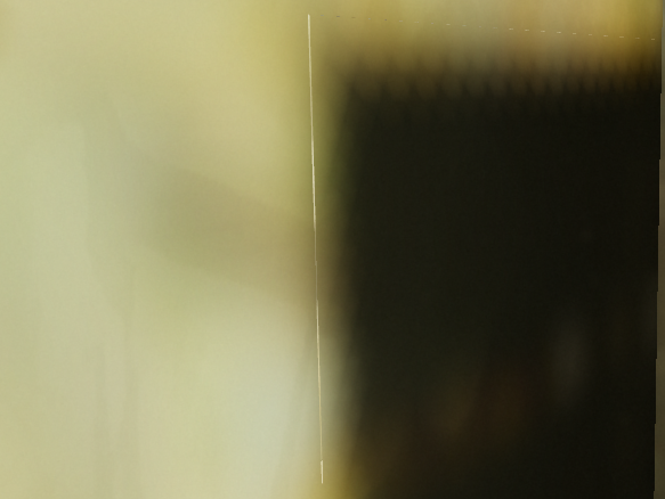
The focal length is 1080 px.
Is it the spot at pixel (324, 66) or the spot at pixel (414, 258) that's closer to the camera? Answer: The spot at pixel (324, 66)
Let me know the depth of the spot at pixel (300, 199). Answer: 66.0 centimeters
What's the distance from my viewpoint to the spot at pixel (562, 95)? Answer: 97.2 centimeters
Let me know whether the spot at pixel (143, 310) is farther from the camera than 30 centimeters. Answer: Yes
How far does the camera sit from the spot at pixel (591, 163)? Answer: 103.6 centimeters
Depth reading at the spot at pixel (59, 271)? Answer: 50.9 centimeters
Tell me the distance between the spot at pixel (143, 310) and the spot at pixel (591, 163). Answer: 60.2 centimeters
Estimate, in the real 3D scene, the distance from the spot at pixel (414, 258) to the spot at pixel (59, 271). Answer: 32.6 centimeters
